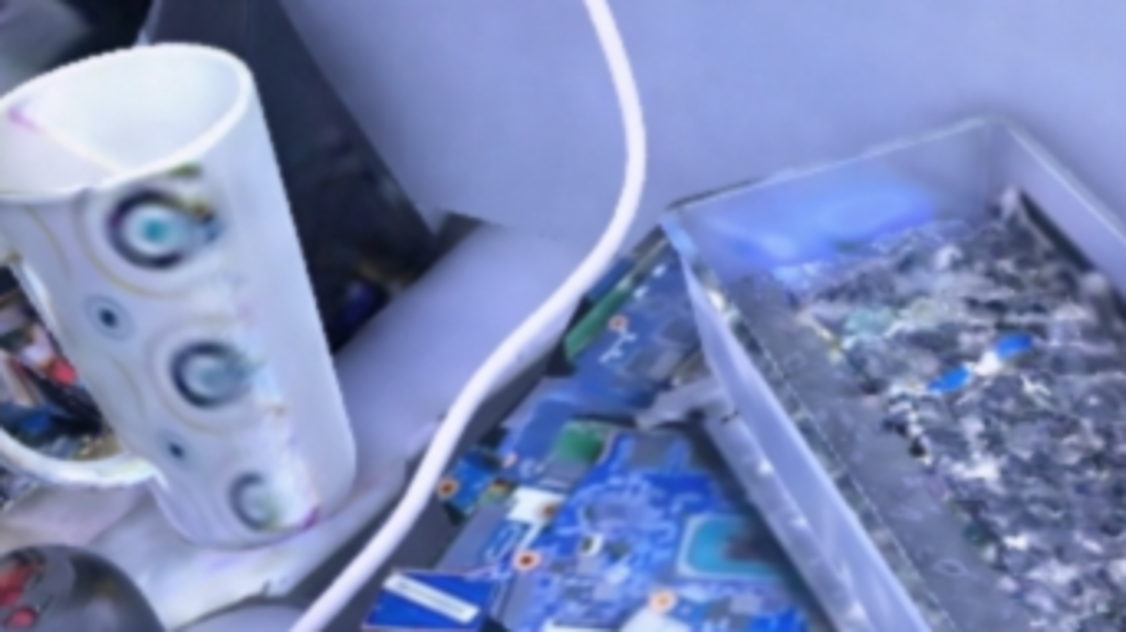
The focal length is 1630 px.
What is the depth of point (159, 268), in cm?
47.0
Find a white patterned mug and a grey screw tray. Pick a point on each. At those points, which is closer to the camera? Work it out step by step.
White patterned mug: pixel (93, 195), depth ≈ 44.9 cm
Grey screw tray: pixel (742, 225), depth ≈ 49.4 cm
Depths: 44.9 < 49.4
Closer to the camera: white patterned mug
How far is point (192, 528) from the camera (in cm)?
54.8
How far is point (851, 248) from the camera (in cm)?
51.3
